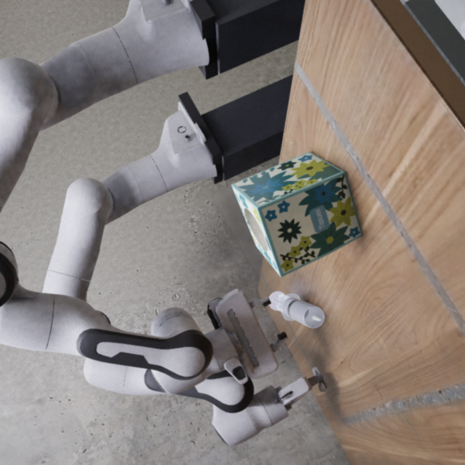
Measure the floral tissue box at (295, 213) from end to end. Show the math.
Physical size ≈ 16.3 cm
Edges: (250, 233), (351, 190)
Size in pixels = sqrt((351 - 250)^2 + (233 - 190)^2) = 110 px
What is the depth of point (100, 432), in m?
1.780
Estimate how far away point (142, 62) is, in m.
1.017
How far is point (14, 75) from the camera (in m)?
0.899
